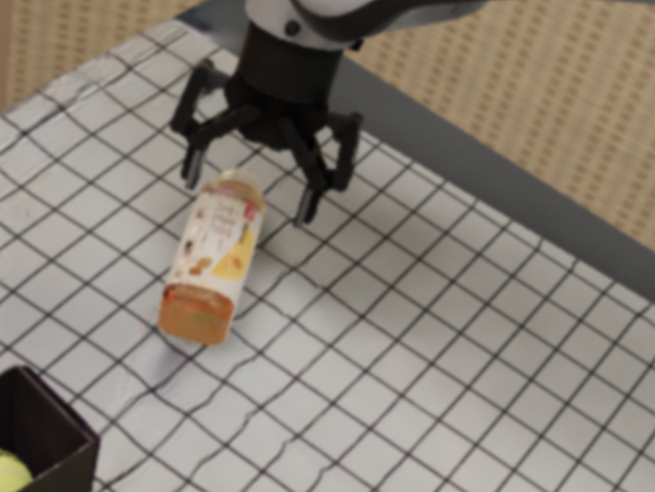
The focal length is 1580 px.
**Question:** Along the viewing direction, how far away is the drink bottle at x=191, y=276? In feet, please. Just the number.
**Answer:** 4.2

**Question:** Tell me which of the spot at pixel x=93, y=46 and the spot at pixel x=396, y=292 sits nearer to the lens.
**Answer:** spot at pixel x=396, y=292

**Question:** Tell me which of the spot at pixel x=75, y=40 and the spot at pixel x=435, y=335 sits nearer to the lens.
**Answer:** spot at pixel x=435, y=335

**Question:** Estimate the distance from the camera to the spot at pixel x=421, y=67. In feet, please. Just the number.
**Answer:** 6.5

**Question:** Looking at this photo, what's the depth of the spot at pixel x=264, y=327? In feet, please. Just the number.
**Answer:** 4.4

